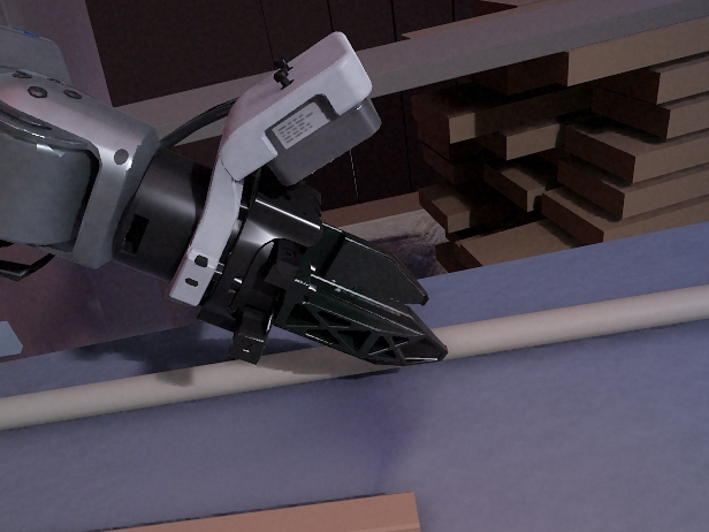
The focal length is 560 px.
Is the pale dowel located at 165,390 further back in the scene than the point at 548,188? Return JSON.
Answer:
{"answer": false}
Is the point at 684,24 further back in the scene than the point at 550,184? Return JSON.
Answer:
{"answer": false}
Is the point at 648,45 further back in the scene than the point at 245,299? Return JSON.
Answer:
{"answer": true}
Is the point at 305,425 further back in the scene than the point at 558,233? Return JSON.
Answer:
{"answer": false}
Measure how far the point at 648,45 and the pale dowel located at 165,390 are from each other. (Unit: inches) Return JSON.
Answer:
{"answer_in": 32.0}
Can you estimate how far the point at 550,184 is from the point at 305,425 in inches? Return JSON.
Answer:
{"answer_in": 38.4}
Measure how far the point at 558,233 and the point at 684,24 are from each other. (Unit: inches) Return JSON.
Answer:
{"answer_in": 15.4}
